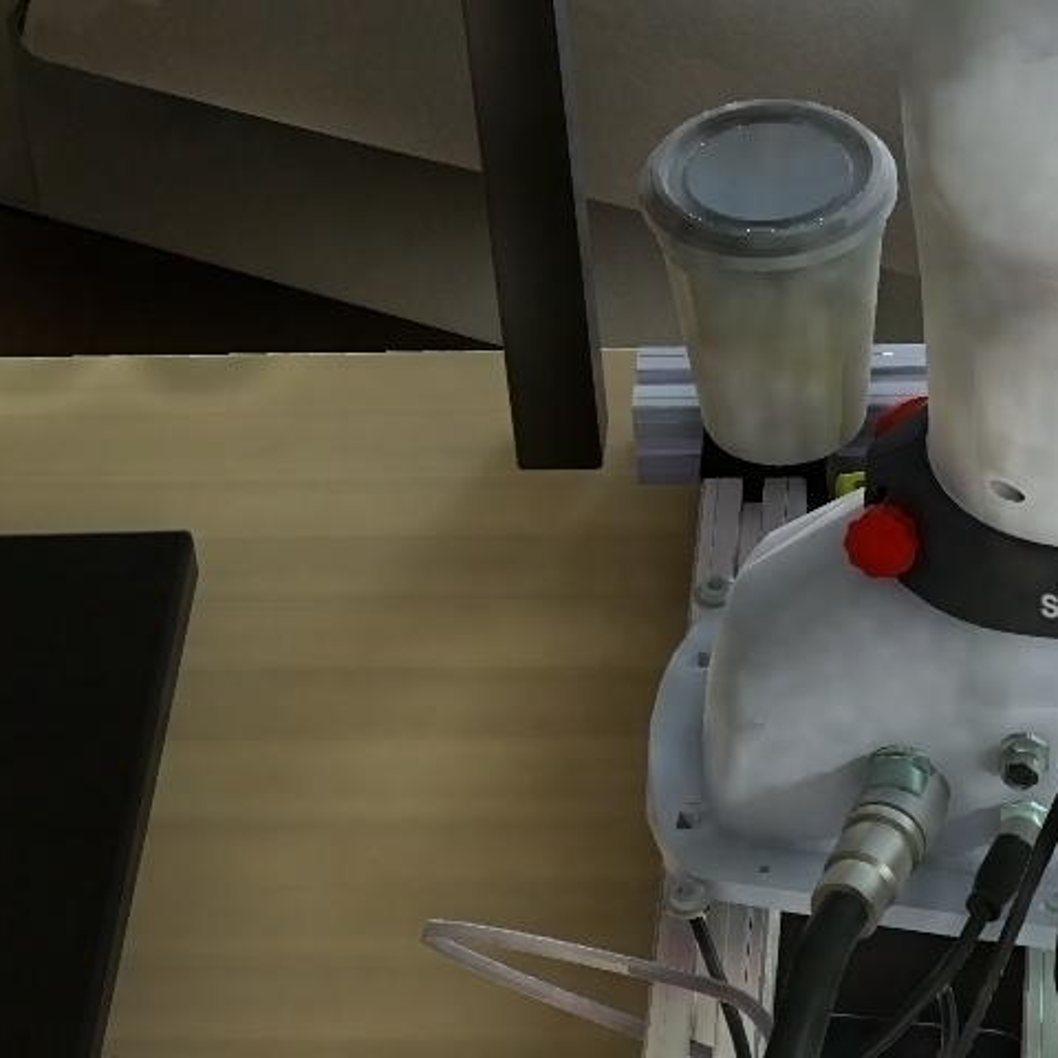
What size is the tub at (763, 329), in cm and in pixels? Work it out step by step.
Actual size ≈ 13.4 cm
Edges: (768, 99), (768, 465)
Size in pixels = 465 − 99 = 366 px
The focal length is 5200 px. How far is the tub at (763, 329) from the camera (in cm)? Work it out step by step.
Depth = focal length × actual size ÷ size in pixels = 5200 × 13.4 ÷ 366 = 190.4 cm
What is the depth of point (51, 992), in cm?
176.4
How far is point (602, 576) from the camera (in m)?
1.94
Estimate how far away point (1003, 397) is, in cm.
159.3
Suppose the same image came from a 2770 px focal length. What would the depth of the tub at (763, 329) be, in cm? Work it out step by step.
Depth = focal length × actual size ÷ size in pixels = 2770 × 13.4 ÷ 366 = 101.4 cm
